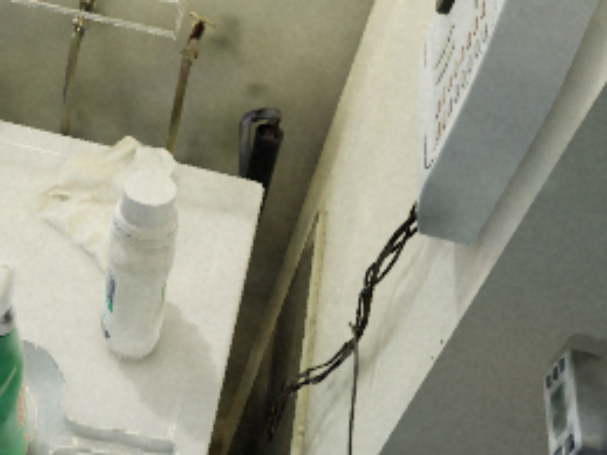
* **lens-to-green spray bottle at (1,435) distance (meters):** 0.801
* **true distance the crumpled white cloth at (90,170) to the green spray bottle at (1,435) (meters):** 0.498
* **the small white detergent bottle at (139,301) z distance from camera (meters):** 0.970
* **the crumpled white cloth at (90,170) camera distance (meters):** 1.211
